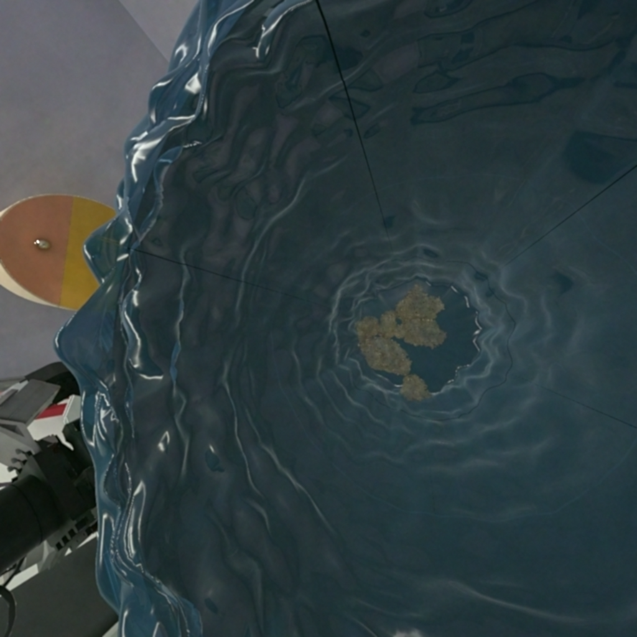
The spot at 60,476 is how far from the camera (mm)? Answer in JSON. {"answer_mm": 180}
Estimate, in the real 3D scene, the distance from the spot at 403,333 to the spot at 60,476. In mm, please. Answer in JSON. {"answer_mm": 362}
How far is the spot at 29,607 located from the spot at 69,18 (mm)? Answer in JSON. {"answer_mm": 1937}
What is the true 3D distance from the spot at 13,620 to the spot at 36,217 (mm)? Answer in JSON. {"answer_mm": 562}
The spot at 91,636 further away than the spot at 13,620? Answer in JSON. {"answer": true}
How far into the scene is the spot at 29,607, counting from the camera (mm)? Answer in JSON. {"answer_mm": 839}
